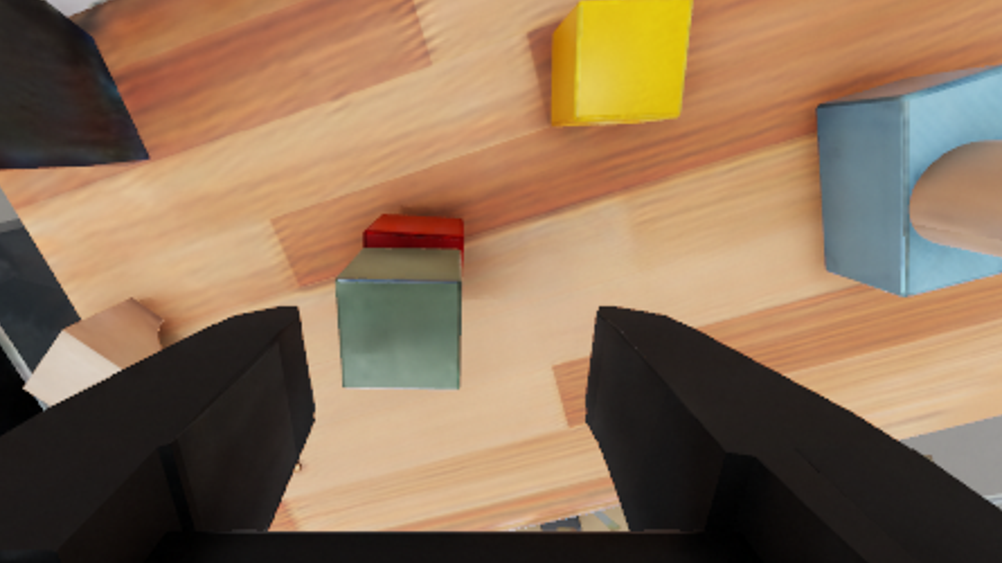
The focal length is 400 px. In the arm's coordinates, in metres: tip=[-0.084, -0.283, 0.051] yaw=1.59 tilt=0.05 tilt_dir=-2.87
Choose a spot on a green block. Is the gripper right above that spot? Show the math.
Green block: pixel (415, 320)
Spot straight below the gripper: (452, 314)
Error right in the picture ≈ -0.009 m
Error up in the picture ≈ -0.002 m
Picture right, in the arm's axes = (cos(yaw), sin(yaw)) = (cos(1.59), sin(1.59)) = (-0.019, 1.000)
Picture up, in the arm's axes = (-sin(yaw), cos(yaw)) = (-1.000, -0.019)
Move = error right · picture right + error up · picture up = -0.009 · (-0.019, 1.000) + (-0.002) · (-1.000, -0.019) = (0.002, -0.009) m
Goal = tip + move = (-0.084, -0.283) + (0.002, -0.009) = (-0.082, -0.292) m
Distance to move = √(0.002² + (-0.009)²) = 0.009 m
Lined up (within 0.02 m)? 0.009 < 0.02, so yes
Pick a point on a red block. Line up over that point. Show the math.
Red block: pixel (431, 235)
Spot straight below the gripper: (452, 314)
Error right in the picture ≈ -0.008 m
Error up in the picture ≈ 0.012 m
Picture right, in the arm's axes = (cos(yaw), sin(yaw)) = (cos(1.59), sin(1.59)) = (-0.019, 1.000)
Picture up, in the arm's axes = (-sin(yaw), cos(yaw)) = (-1.000, -0.019)
Move = error right · picture right + error up · picture up = -0.008 · (-0.019, 1.000) + 0.012 · (-1.000, -0.019) = (-0.012, -0.008) m
Goal = tip + move = (-0.084, -0.283) + (-0.012, -0.008) = (-0.096, -0.291) m
Distance to move = √((-0.012)² + (-0.008)²) = 0.014 m
Lined up before the move (within 0.02 m)? 0.014 < 0.02, so yes
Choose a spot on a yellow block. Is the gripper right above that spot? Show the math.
Yellow block: pixel (595, 75)
Spot straight below the gripper: (452, 314)
Error right in the picture ≈ 0.036 m
Error up in the picture ≈ 0.055 m
Picture right, in the arm's axes = (cos(yaw), sin(yaw)) = (cos(1.59), sin(1.59)) = (-0.019, 1.000)
Picture up, in the arm's axes = (-sin(yaw), cos(yaw)) = (-1.000, -0.019)
Move = error right · picture right + error up · picture up = 0.036 · (-0.019, 1.000) + 0.055 · (-1.000, -0.019) = (-0.056, 0.035) m
Goal = tip + move = (-0.084, -0.283) + (-0.056, 0.035) = (-0.140, -0.248) m
Distance to move = √((-0.056)² + 0.035²) = 0.066 m
Lined up (within 0.02 m)? 0.066 ≥ 0.02, so no
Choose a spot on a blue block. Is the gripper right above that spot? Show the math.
Blue block: pixel (872, 188)
Spot straight below the gripper: (452, 314)
Error right in the picture ≈ 0.127 m
Error up in the picture ≈ 0.026 m
Picture right, in the arm's axes = (cos(yaw), sin(yaw)) = (cos(1.59), sin(1.59)) = (-0.019, 1.000)
Picture up, in the arm's axes = (-sin(yaw), cos(yaw)) = (-1.000, -0.019)
Move = error right · picture right + error up · picture up = 0.127 · (-0.019, 1.000) + 0.026 · (-1.000, -0.019) = (-0.028, 0.127) m
Goal = tip + move = (-0.084, -0.283) + (-0.028, 0.127) = (-0.112, -0.156) m
Distance to move = √((-0.028)² + 0.127²) = 0.130 m
Lined up (within 0.02 m)? 0.130 ≥ 0.02, so no
